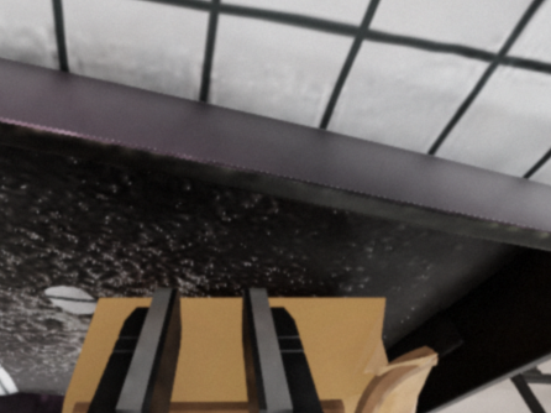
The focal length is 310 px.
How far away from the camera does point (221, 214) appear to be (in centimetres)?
11.6

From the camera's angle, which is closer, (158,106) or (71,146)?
(71,146)

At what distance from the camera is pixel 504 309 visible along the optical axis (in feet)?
0.517

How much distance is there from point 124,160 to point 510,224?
0.287 feet

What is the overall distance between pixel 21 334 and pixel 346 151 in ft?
0.665

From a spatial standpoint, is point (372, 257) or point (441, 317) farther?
point (441, 317)

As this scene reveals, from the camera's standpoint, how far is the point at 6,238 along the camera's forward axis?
0.111 meters

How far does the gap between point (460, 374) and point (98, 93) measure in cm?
19.2

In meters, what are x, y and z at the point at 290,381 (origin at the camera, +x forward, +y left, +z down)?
(0.079, -0.002, 0.038)

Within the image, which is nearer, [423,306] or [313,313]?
[313,313]

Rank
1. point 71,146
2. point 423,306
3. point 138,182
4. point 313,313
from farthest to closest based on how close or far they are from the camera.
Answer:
point 423,306 > point 313,313 > point 138,182 > point 71,146

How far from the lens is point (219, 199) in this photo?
4.32 inches

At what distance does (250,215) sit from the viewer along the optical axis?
4.64 inches

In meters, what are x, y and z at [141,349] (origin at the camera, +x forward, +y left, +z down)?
(0.075, 0.033, 0.033)

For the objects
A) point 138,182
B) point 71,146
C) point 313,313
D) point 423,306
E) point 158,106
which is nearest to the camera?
point 71,146

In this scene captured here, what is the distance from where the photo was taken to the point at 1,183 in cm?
9.2

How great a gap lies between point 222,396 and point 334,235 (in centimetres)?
6.7

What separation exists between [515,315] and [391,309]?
1.88 inches

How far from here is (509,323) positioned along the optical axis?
0.510ft

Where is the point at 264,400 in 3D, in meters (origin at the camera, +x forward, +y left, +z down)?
(0.070, 0.004, 0.038)

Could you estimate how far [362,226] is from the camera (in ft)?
0.425

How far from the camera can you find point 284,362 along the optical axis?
0.272ft

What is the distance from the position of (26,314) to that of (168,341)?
0.128m
